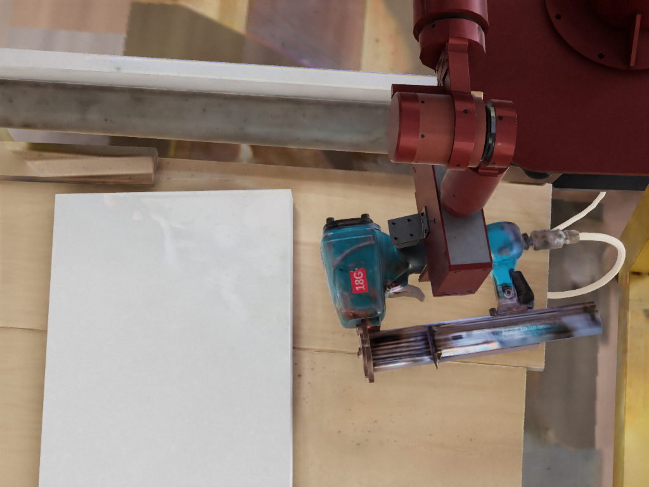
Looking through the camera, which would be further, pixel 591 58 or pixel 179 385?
pixel 591 58

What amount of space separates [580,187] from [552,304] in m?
0.21

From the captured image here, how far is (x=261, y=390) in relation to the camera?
141.8 cm

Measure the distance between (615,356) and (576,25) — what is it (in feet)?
1.66

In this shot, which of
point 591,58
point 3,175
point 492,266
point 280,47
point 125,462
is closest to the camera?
point 492,266

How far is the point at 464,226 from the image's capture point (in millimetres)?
1282

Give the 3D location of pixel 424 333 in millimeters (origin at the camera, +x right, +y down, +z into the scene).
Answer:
(102, 93, 1394)

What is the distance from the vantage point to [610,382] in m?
2.07

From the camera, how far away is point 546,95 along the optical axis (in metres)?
1.97

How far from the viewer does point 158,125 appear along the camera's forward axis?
1587 mm

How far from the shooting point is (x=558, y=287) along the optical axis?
6.947 feet

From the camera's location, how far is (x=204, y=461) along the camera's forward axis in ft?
4.59

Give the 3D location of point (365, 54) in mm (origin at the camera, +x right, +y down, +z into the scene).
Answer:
(68, -313, 2252)

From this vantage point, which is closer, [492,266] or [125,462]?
[492,266]

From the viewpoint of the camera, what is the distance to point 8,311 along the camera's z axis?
1.50 meters

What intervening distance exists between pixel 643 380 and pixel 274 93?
688 mm

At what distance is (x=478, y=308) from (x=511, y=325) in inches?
3.58

